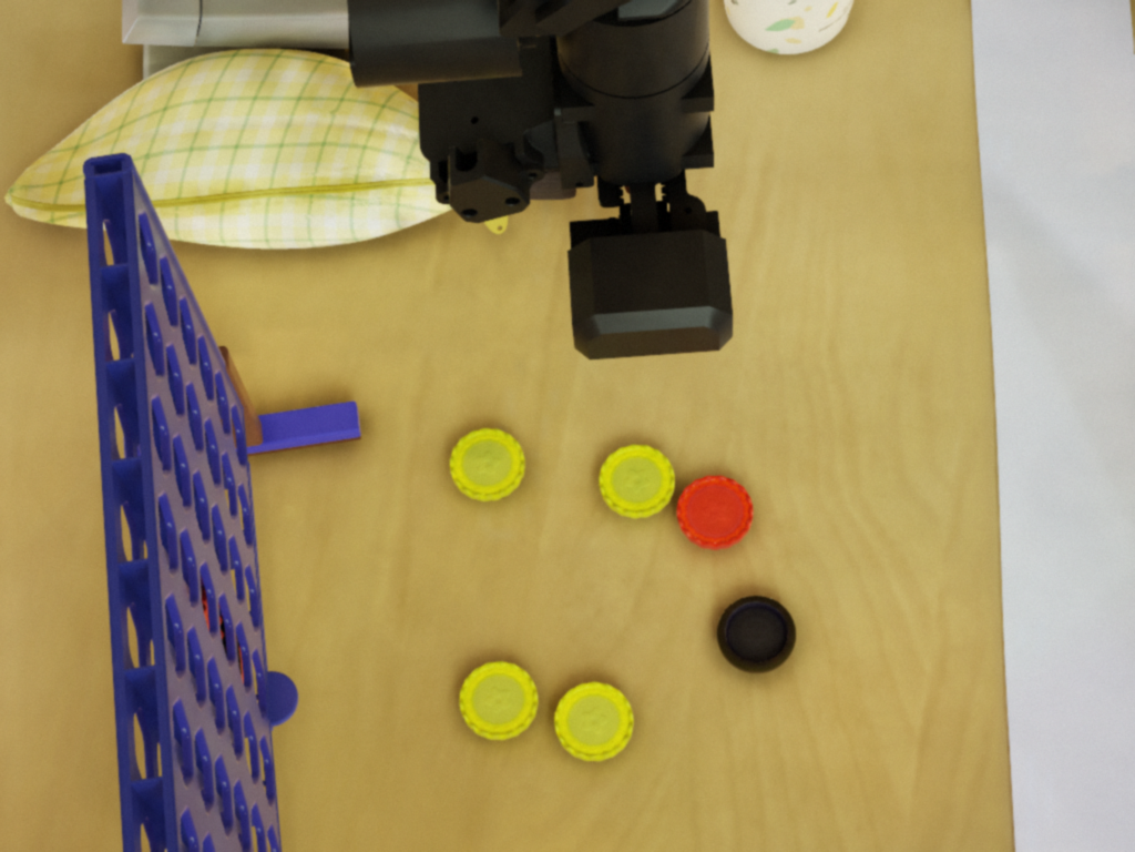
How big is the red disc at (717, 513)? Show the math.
Actual size ≈ 3.2 cm
Opposite edges: (677, 513), (753, 513)
Size in the image = 753 - 677 = 76 px
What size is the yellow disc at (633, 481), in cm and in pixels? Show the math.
Actual size ≈ 3.2 cm
Opposite edges: (598, 481), (675, 481)
Size in the image = 675 - 598 = 77 px
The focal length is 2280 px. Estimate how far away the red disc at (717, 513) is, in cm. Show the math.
Distance from the camera = focal length * actual size / size in the image = 2280 * 3.2 / 76 = 96.0 cm
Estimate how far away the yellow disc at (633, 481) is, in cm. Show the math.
Distance from the camera = focal length * actual size / size in the image = 2280 * 3.2 / 77 = 94.8 cm
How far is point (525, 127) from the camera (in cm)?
87.0
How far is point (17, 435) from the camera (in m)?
0.99
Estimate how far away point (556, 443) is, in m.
0.98
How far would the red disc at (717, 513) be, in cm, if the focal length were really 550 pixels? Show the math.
Distance from the camera = focal length * actual size / size in the image = 550 * 3.2 / 76 = 23.2 cm
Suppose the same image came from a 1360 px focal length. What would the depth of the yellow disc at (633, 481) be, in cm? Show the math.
Distance from the camera = focal length * actual size / size in the image = 1360 * 3.2 / 77 = 56.5 cm
